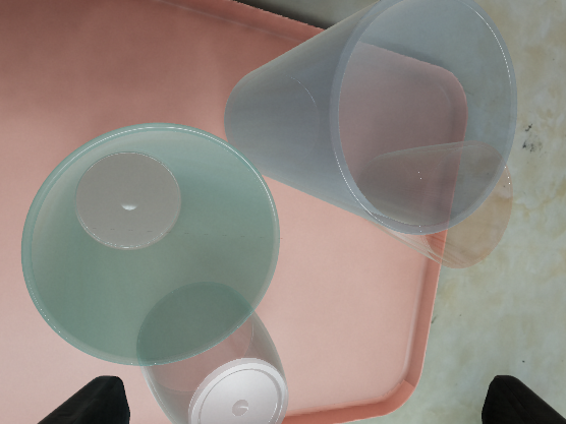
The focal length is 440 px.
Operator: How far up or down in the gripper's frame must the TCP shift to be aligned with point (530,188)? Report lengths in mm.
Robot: down 91 mm
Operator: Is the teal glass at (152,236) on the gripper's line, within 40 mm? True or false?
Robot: false
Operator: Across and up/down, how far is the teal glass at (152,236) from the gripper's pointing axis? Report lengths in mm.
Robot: left 84 mm, then down 46 mm
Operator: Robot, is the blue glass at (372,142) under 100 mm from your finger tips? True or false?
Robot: false
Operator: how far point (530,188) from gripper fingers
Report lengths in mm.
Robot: 371 mm
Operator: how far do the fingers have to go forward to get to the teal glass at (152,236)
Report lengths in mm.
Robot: 141 mm
